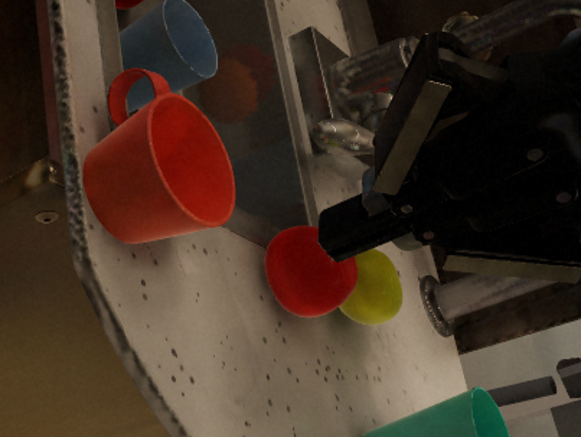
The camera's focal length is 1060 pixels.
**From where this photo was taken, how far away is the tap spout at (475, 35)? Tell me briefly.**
Estimated at 63.8 cm.

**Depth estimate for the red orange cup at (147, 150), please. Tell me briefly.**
40.6 cm from the camera.

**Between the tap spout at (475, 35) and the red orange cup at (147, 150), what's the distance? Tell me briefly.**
roughly 29.5 cm

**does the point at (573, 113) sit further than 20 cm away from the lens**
yep

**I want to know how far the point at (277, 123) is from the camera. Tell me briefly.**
63.8 cm.

